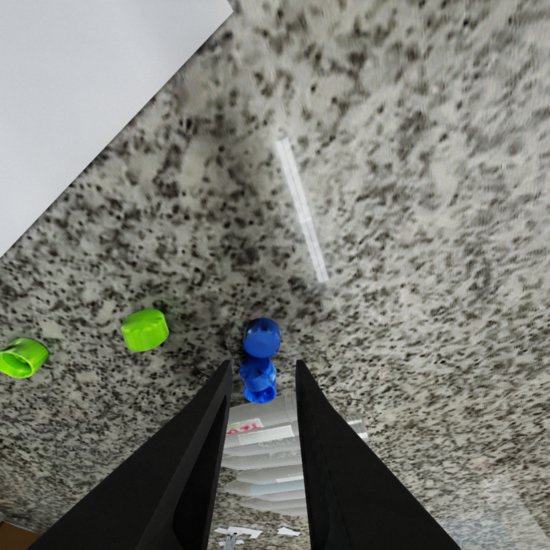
> What is the range offset of the open green cap @ [24, 351] behind point [466, 97]?
4.7 cm
> Which is the far one, the blue cap @ [266, 330] or point [357, 48]?
the blue cap @ [266, 330]
> closer one? point [516, 140] / point [152, 357]
point [516, 140]
